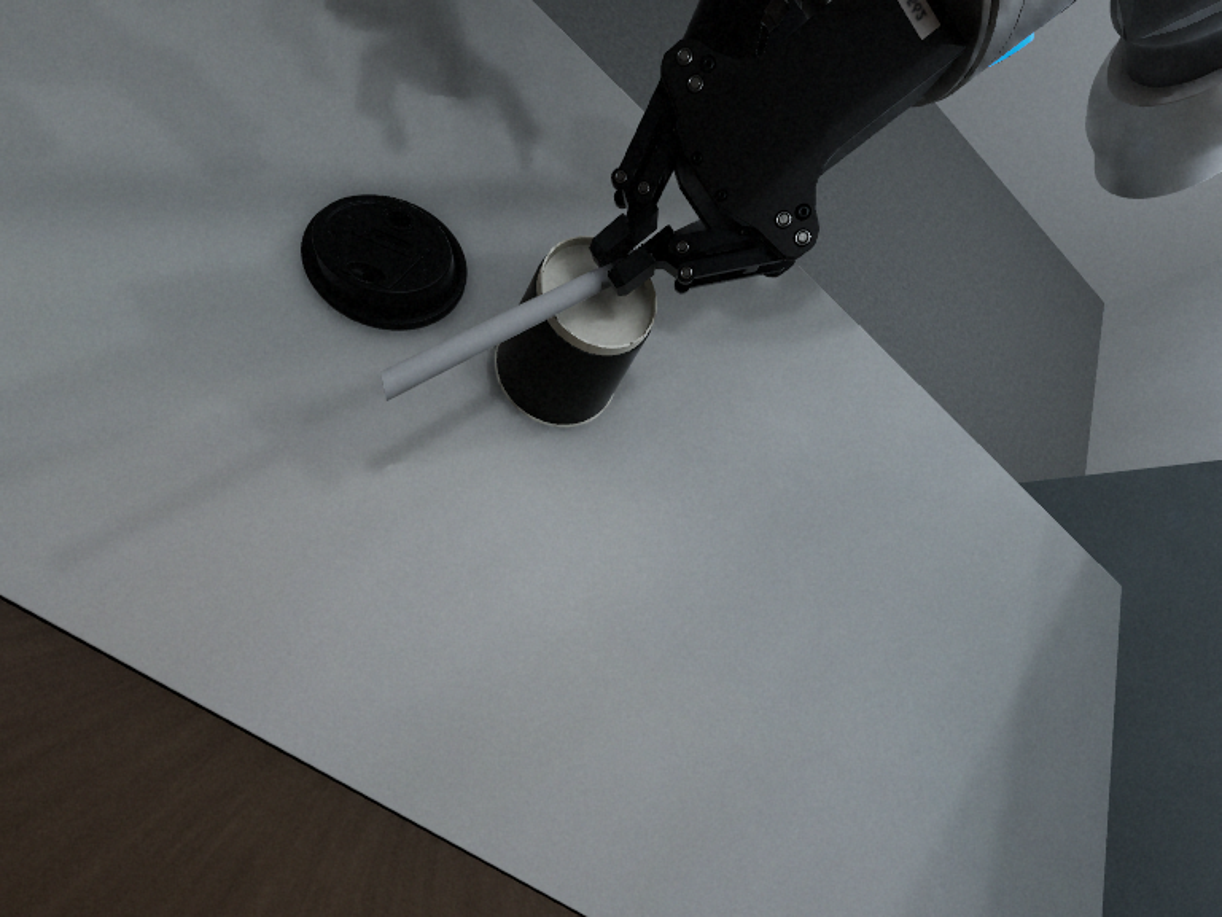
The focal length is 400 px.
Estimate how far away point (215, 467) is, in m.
0.198
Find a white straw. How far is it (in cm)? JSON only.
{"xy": [471, 346], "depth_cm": 14.5}
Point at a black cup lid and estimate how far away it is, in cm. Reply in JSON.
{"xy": [352, 244], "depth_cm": 22.2}
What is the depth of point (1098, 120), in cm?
28.4
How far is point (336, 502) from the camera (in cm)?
21.3
